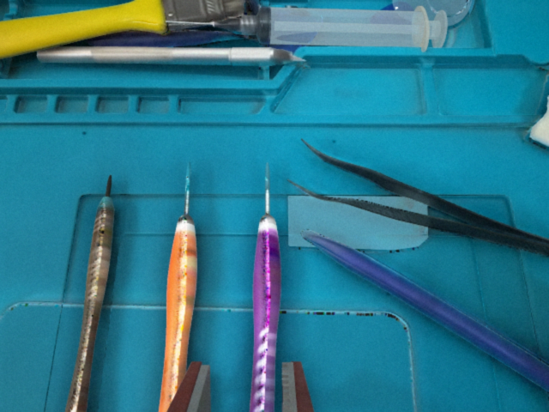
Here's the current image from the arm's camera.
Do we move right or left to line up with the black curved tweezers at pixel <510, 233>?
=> Relative to the gripper, the black curved tweezers at pixel <510, 233> is on the right.
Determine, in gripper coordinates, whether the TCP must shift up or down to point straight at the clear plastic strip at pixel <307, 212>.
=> For pointing at the clear plastic strip at pixel <307, 212>, the required vertical shift in the end effector's frame is up.
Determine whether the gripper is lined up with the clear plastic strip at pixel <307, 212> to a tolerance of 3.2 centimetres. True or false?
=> False.
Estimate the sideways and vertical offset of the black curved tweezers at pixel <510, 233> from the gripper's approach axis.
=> To line the gripper up with the black curved tweezers at pixel <510, 233> in its own frame, it should move 11.1 centimetres to the right and 4.8 centimetres up.
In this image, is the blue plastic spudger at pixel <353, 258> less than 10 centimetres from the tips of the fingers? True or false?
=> True.
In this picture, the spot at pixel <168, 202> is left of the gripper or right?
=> In the photo, the spot at pixel <168, 202> is found to the left of the gripper.
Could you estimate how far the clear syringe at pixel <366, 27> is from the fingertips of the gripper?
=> The gap from the gripper tips to the clear syringe at pixel <366, 27> is around 17.5 centimetres.
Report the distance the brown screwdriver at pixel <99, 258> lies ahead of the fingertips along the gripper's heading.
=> Depth-wise, along the approach, the brown screwdriver at pixel <99, 258> lies in front of the fingers by 3.2 centimetres.
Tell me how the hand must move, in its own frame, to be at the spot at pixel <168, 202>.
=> The TCP reaches the spot at pixel <168, 202> after a tool-frame translation of 3.8 centimetres to the left, 5.9 centimetres up and 5.7 centimetres forward.
